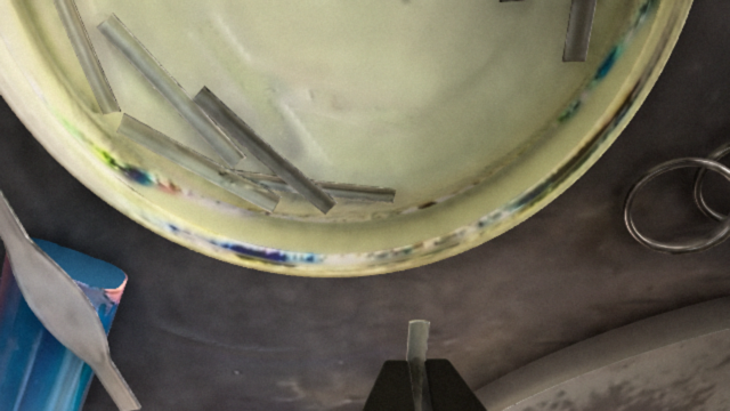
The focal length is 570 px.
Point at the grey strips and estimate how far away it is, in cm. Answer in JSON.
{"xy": [376, 195], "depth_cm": 11.2}
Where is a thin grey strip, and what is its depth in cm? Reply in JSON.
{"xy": [216, 171], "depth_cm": 10.9}
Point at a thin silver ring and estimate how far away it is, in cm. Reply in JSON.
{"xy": [712, 239], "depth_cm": 11.6}
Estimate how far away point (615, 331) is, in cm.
13.3
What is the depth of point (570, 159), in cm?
9.8
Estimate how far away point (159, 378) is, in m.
0.142
